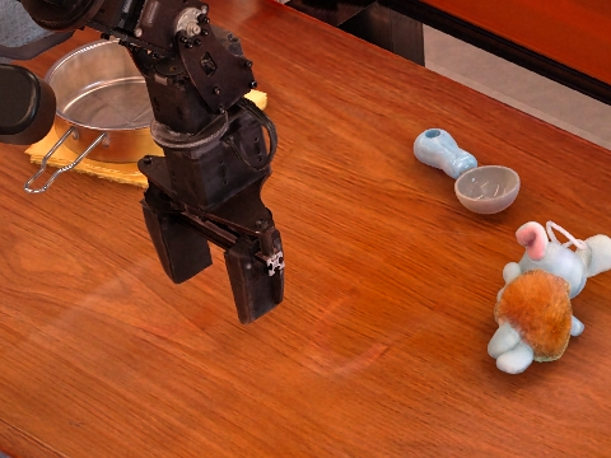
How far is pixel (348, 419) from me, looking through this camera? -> 1.71 m
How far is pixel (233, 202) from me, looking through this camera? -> 1.68 m
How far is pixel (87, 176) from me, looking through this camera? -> 1.90 m
